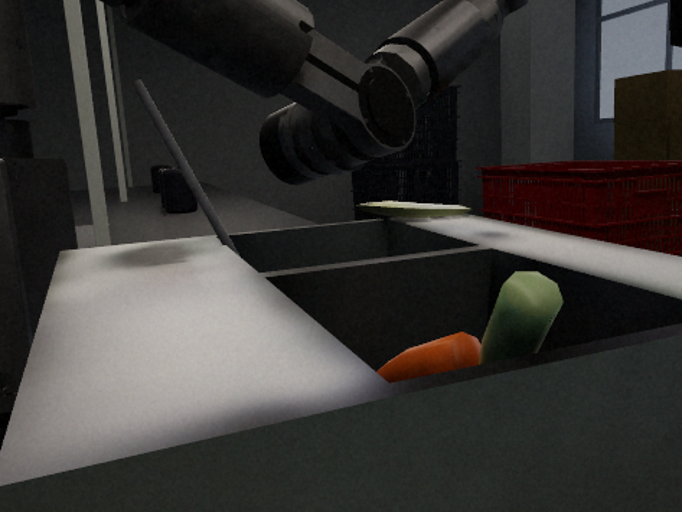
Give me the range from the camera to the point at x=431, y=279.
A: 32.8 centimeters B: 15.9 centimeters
B
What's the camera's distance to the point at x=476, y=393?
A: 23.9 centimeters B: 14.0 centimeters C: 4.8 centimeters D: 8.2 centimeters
D
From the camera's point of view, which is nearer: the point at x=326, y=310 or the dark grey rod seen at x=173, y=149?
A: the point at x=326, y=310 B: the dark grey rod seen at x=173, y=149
A
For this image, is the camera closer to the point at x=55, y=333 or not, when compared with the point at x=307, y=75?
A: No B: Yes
B
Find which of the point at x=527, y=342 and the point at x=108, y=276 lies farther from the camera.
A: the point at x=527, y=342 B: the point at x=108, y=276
B
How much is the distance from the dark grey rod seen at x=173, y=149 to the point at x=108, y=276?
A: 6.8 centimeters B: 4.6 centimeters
B
